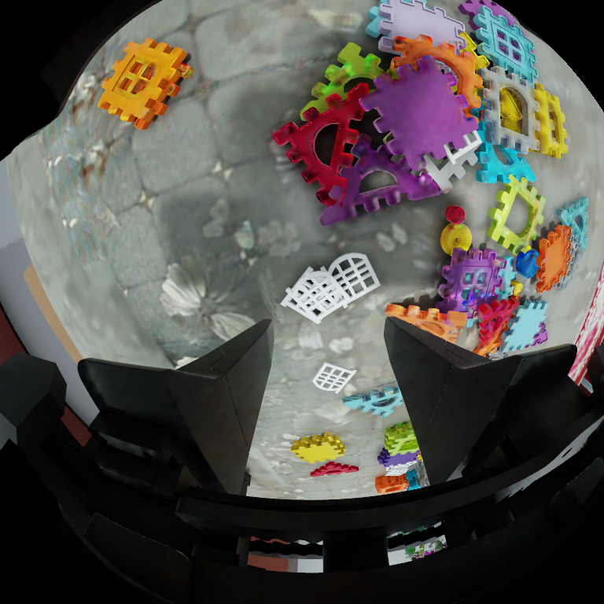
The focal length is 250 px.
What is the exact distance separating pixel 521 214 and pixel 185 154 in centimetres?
23.5

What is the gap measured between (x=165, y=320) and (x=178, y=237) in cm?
7.2

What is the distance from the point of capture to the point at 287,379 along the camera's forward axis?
20.4 cm

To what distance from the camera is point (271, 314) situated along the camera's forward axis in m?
0.171

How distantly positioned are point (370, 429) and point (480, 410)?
240mm

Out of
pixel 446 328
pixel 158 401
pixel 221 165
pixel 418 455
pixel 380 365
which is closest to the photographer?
pixel 158 401

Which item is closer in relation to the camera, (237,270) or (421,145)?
(421,145)

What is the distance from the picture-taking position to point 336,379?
199 millimetres

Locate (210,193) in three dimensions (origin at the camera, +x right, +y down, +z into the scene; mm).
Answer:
(-54, -64, 129)

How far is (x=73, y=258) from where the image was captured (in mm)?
147

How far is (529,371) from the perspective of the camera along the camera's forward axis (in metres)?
0.034

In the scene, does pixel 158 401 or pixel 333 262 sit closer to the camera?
pixel 158 401

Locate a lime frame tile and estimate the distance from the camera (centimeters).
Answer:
(535,204), 11.2 centimeters

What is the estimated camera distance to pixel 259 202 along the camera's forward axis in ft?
0.434

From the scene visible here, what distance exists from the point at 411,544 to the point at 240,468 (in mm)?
56

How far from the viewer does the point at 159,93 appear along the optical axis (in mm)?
85

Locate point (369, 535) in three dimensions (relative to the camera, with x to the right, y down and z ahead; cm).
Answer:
(1.0, 3.5, 2.4)

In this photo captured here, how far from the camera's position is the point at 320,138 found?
0.371ft
